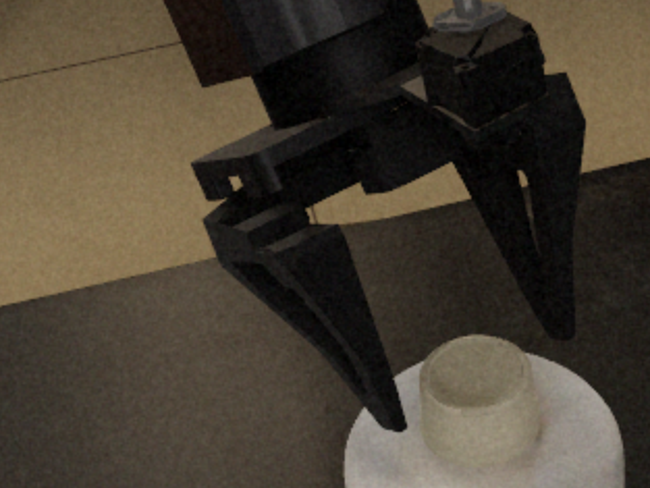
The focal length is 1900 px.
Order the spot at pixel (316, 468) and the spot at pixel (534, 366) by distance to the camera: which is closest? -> spot at pixel (534, 366)
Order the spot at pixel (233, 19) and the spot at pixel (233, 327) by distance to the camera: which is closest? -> spot at pixel (233, 19)
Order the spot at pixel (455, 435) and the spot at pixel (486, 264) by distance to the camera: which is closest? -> spot at pixel (455, 435)
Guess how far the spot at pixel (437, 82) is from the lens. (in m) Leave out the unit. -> 0.510
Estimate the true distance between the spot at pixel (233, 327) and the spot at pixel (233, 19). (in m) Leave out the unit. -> 0.383
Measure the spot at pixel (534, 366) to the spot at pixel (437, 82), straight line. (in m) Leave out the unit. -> 0.167
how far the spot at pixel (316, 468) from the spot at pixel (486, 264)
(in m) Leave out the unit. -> 0.149
